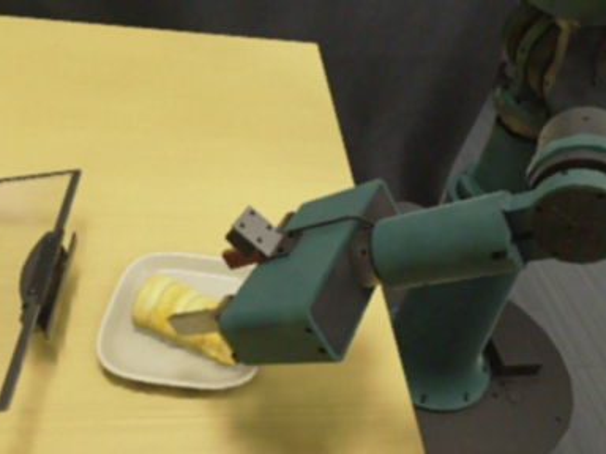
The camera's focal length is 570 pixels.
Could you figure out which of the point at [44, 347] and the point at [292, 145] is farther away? I'd go with the point at [292, 145].
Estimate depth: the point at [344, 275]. Roughly 360 mm from the viewpoint.
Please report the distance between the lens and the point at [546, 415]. 1072 mm, roughly.
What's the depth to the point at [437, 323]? Roughly 962 mm.
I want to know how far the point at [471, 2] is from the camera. Somewhere near 1516 mm.
